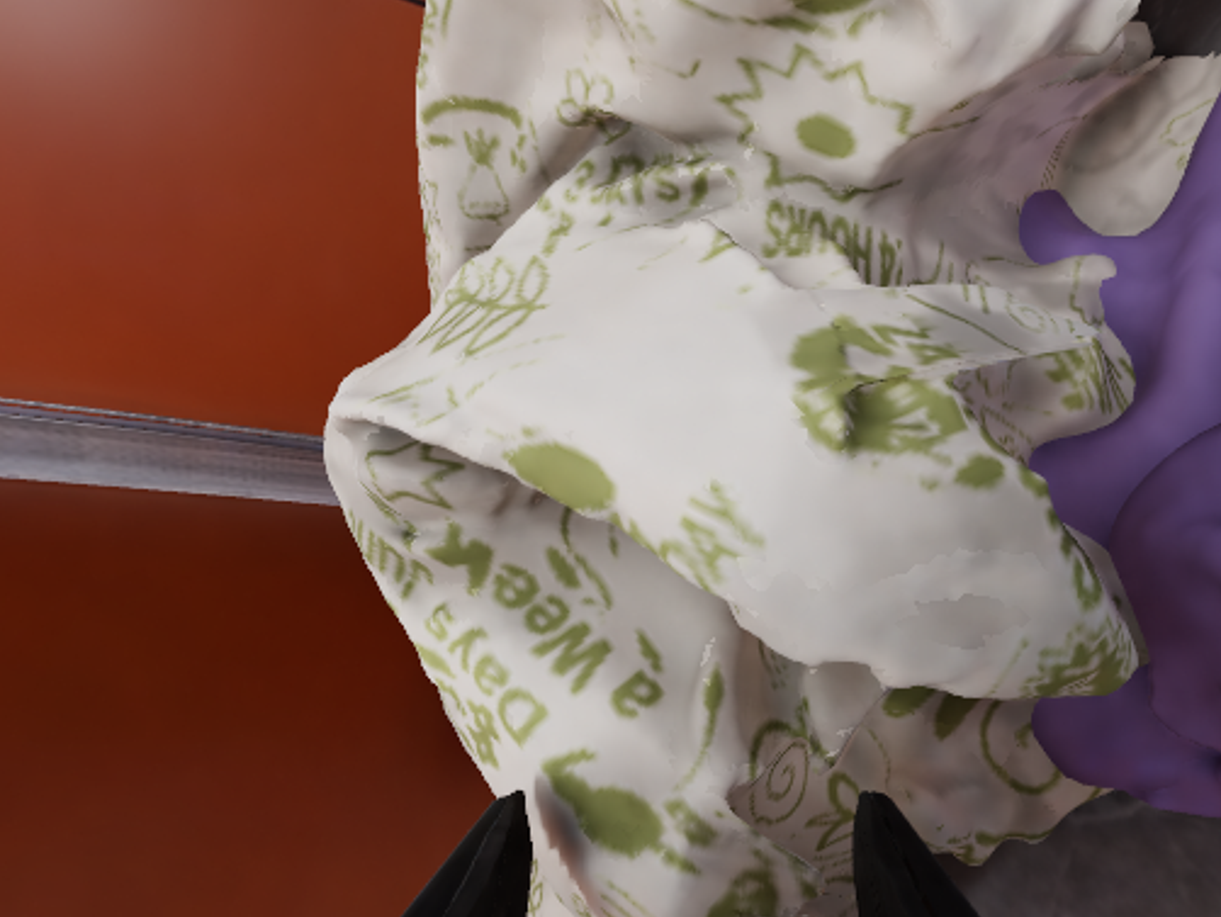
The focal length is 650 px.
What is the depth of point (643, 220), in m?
0.103
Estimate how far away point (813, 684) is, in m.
0.096
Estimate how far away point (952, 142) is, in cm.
10.5
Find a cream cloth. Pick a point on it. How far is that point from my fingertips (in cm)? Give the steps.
Where the fingertips would meet: at (687, 831), depth: about 9.1 cm
Cream cloth: at (786, 234), depth: about 9.8 cm
Forward = object depth - fingertip depth = 9.8 - 9.1 = 0.7 cm
Right of the fingertips: about 1.5 cm
Down from the fingertips: about -8.7 cm
Total distance = sqrt(forward^2 + right^2 + down^2) = sqrt(0.7^2 + 1.5^2 + (-8.7)^2) = 8.9 cm
